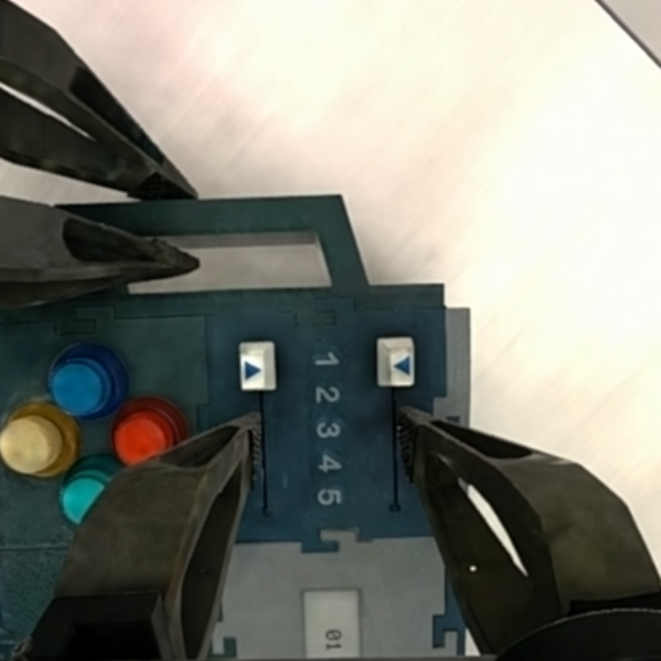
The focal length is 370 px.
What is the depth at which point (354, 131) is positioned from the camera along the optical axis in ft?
0.79

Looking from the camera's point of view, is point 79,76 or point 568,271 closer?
point 79,76

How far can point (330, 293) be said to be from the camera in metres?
0.15

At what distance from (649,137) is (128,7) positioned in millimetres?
332

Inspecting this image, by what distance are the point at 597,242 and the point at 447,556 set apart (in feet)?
0.77

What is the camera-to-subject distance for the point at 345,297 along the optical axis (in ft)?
0.51

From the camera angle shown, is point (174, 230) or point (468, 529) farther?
point (174, 230)

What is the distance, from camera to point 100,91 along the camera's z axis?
0.418ft

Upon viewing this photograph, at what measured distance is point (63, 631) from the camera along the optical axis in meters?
0.05

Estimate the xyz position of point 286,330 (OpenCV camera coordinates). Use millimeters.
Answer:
(-19, 1, 154)

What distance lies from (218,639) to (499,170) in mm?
301

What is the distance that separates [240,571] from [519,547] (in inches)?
5.20

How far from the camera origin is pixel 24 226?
0.10 meters

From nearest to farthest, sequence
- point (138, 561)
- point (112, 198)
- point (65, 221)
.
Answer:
point (138, 561)
point (65, 221)
point (112, 198)

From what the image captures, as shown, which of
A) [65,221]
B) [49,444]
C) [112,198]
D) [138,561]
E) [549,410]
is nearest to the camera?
[138,561]

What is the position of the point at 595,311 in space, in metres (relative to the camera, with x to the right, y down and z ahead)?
(0.172, -0.010, 0.253)

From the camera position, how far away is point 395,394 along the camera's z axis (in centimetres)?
15.8

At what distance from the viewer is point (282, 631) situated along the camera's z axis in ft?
0.52

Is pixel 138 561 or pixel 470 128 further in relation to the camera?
pixel 470 128

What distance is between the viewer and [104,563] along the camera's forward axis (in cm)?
6.3

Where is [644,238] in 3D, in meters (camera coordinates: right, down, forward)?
(0.200, -0.057, 0.253)

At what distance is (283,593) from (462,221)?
232 millimetres

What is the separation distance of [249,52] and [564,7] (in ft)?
0.64
